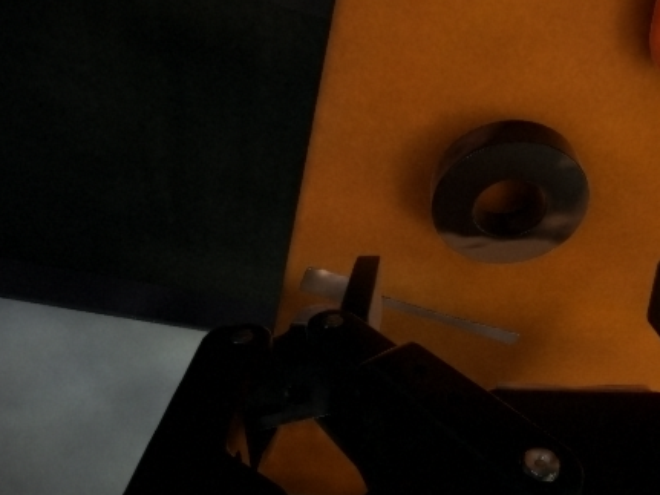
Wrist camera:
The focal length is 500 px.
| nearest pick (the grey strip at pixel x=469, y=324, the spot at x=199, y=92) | the grey strip at pixel x=469, y=324 |
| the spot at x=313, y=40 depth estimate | 771 mm |
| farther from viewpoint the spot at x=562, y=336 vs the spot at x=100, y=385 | the spot at x=100, y=385 |
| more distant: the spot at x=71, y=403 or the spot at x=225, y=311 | the spot at x=225, y=311 |
